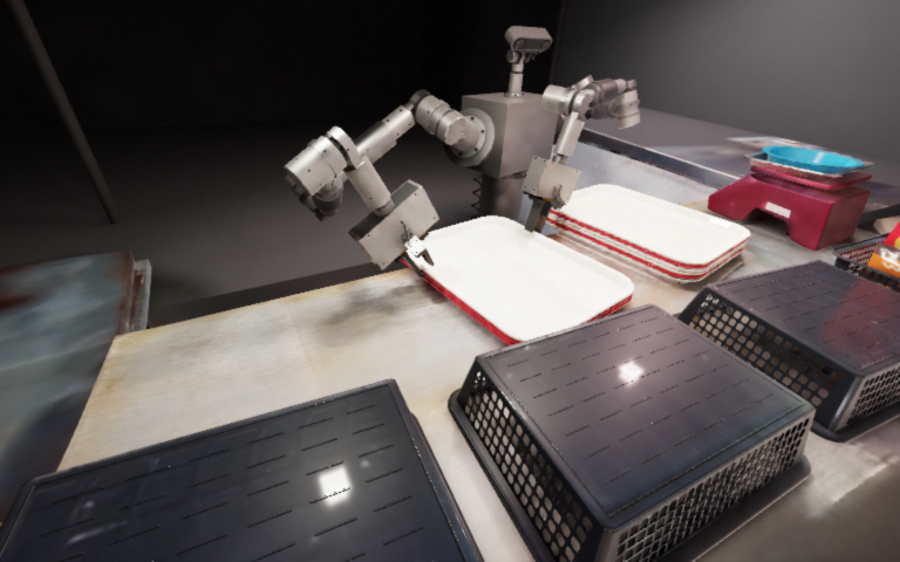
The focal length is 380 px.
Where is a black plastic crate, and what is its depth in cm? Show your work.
Pixel: (673, 416)
Opposite edges: (492, 486), (797, 394)
Span in pixels = √((797 - 492)² + (486 - 394)²) = 319 px
Real span ≈ 38.3 cm
Distance from the camera = focal length × real span / span in pixels = 380 × 38.3 / 319 = 45.6 cm
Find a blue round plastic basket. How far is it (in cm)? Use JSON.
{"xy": [810, 158], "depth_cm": 115.1}
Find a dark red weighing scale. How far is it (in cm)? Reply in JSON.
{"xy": [829, 219], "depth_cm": 101.3}
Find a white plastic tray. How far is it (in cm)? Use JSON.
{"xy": [710, 238], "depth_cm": 96.9}
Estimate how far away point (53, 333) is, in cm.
75.9
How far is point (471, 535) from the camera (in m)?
0.39
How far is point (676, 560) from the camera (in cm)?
37.9
